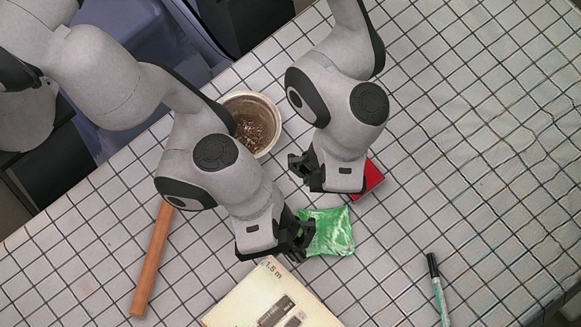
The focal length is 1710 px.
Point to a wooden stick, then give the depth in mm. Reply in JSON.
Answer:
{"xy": [167, 214], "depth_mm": 2994}

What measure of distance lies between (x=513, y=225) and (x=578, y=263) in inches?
5.04

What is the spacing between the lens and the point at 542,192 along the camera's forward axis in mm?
2977

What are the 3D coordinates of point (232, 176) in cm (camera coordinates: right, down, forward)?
(-8.9, 2.0, 261.7)

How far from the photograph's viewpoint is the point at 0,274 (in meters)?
3.010

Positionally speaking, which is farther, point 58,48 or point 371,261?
point 371,261

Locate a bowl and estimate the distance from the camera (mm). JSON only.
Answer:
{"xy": [253, 95], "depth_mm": 3030}

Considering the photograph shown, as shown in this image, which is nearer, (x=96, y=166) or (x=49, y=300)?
(x=49, y=300)

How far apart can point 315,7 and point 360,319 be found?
597 mm

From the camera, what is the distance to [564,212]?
116.58 inches

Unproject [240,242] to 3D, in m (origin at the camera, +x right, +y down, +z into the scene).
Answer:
(-0.079, 0.124, 2.703)

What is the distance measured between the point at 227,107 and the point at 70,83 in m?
0.630

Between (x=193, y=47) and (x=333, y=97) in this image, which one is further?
(x=193, y=47)

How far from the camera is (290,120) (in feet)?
10.052

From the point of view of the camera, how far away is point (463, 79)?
3.063 meters

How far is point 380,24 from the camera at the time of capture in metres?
3.113

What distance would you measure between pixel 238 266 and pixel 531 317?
20.19 inches

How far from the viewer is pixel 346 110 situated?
264.6cm

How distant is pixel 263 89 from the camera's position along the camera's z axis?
3089 mm
